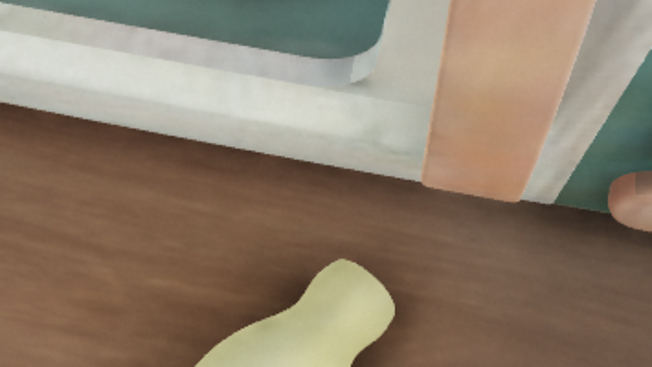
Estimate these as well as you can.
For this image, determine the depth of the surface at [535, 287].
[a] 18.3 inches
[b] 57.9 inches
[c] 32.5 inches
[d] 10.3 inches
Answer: d
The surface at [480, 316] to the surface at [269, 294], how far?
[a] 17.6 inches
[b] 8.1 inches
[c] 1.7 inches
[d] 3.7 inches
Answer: c
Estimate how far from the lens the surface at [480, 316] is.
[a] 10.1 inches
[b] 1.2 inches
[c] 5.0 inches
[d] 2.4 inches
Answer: a
